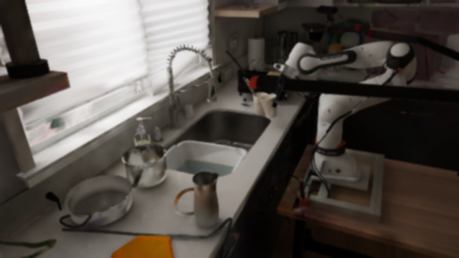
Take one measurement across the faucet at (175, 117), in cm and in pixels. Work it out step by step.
Physical size: about 17.2 cm
Edges: (174, 97), (176, 129)
Size in pixels = sqrt((176 - 174)^2 + (129 - 97)^2) = 32 px
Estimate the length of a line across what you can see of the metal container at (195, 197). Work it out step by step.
Physical size: about 16.3 cm
Edges: (195, 173), (195, 221)
Size in pixels = 221 - 173 = 48 px
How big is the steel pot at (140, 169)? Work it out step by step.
Physical size: about 15.6 cm
Edges: (124, 167), (166, 163)
Size in pixels = sqrt((166 - 124)^2 + (167 - 163)^2) = 42 px
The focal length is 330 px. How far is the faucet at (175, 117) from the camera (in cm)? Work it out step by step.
Depth = focal length * physical size / size in pixels = 330 * 17.2 / 32 = 177.4 cm
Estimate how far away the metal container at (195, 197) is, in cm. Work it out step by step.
Depth = focal length * physical size / size in pixels = 330 * 16.3 / 48 = 112.1 cm
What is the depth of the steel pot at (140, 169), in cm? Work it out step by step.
Depth = focal length * physical size / size in pixels = 330 * 15.6 / 42 = 122.6 cm
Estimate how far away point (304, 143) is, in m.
2.52
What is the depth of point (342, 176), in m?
1.51
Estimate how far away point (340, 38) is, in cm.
291.6
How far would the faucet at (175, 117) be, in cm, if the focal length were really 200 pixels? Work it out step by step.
Depth = focal length * physical size / size in pixels = 200 * 17.2 / 32 = 107.5 cm
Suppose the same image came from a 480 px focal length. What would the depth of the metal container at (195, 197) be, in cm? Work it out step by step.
Depth = focal length * physical size / size in pixels = 480 * 16.3 / 48 = 163.0 cm
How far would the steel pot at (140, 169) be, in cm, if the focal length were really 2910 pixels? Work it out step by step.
Depth = focal length * physical size / size in pixels = 2910 * 15.6 / 42 = 1080.9 cm
